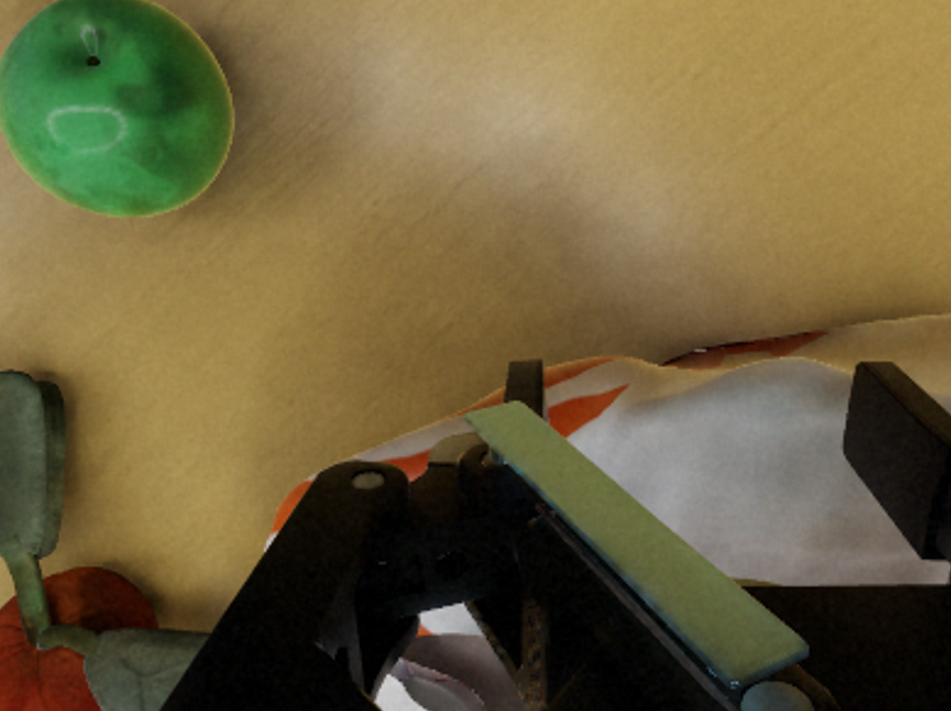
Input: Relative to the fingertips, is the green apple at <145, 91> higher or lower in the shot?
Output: higher
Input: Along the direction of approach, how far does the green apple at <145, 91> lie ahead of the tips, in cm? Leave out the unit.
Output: 13.5
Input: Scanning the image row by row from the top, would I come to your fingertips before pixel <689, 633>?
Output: yes
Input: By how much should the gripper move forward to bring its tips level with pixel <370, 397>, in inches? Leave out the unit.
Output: 7.1
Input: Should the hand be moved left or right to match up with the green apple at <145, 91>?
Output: left
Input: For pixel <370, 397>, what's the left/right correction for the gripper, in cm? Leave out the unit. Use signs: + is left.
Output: 10.9
